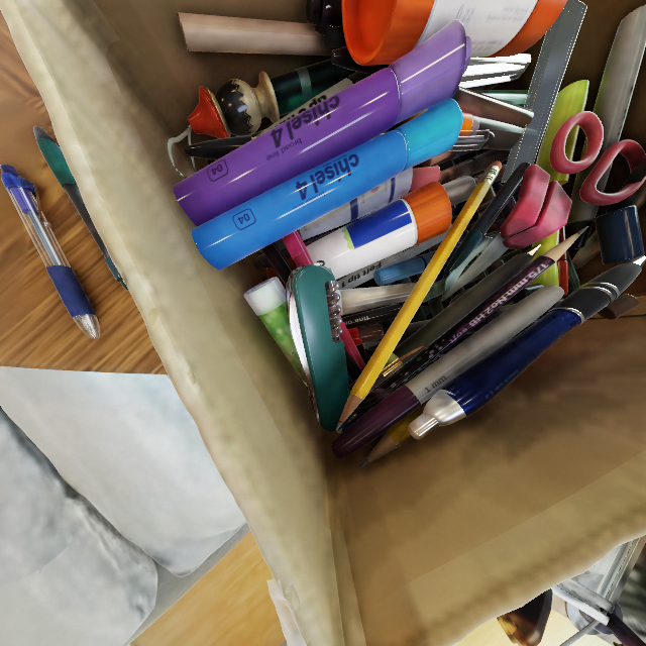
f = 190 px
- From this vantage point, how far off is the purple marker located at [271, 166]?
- 2.8 inches.
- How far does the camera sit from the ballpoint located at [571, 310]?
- 3.3 inches.
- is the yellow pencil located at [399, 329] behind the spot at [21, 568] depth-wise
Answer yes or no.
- No.
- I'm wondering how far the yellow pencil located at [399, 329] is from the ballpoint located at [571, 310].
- 3.0 inches.
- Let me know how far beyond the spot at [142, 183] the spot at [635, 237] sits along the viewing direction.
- 1.8 inches.
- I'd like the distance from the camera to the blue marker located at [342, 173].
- 2.9 inches.
